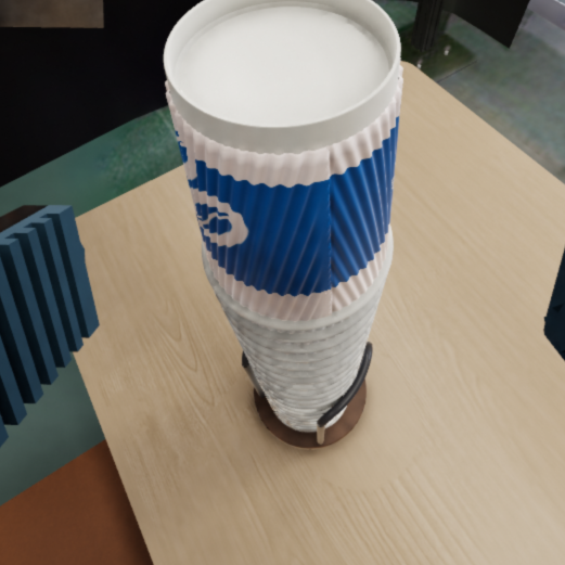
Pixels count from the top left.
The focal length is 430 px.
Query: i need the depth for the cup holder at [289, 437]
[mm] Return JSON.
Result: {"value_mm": 414}
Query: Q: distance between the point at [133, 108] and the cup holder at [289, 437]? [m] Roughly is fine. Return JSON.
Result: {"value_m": 1.36}
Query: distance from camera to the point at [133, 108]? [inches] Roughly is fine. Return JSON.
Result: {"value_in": 57}
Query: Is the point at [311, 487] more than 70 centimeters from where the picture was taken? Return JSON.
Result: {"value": false}
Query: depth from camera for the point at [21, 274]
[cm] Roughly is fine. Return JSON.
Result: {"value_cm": 6}
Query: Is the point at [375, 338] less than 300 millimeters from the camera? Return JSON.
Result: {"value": false}
